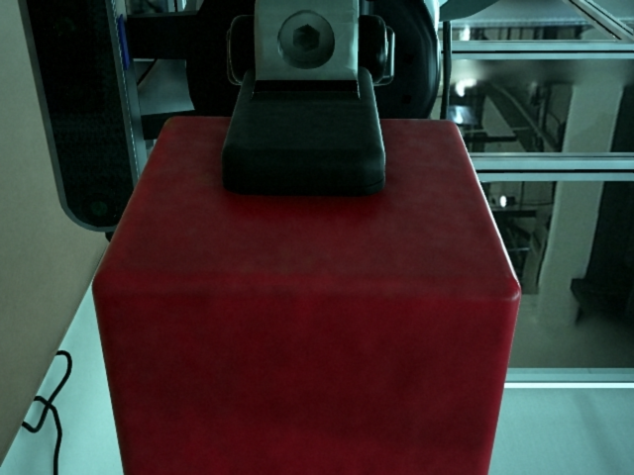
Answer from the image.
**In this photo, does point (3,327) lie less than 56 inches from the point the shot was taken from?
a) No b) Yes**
b)

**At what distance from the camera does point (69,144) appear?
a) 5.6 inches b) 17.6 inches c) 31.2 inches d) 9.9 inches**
d)

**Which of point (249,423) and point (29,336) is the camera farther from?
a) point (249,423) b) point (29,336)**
b)

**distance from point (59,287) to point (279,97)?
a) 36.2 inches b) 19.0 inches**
a)

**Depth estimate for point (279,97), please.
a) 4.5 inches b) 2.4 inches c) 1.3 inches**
a)

